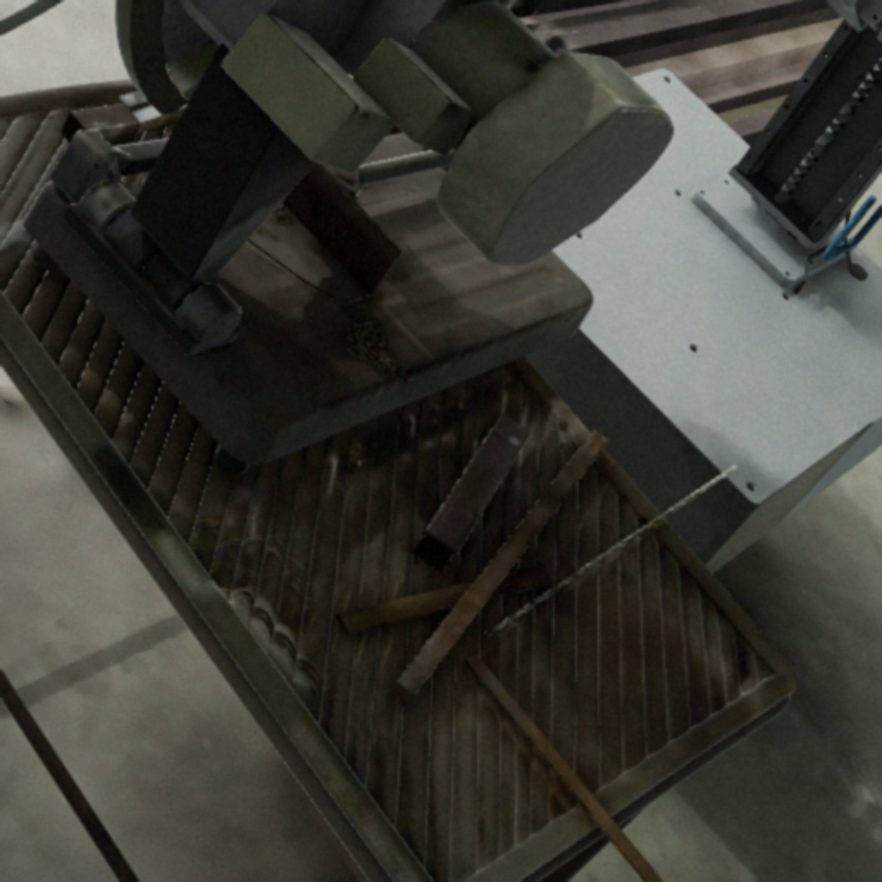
Q1. distance from camera to the long reddish brown bar at <460, 522> in m?
A1. 1.3 metres

Q2. is the long reddish brown bar at <460, 522> over 0.059 metres wide
(yes/no)
A2. no

Q3. farther from camera: the yellowish-brown strip at <429, 603> or the thin grey cord?
A3. the yellowish-brown strip

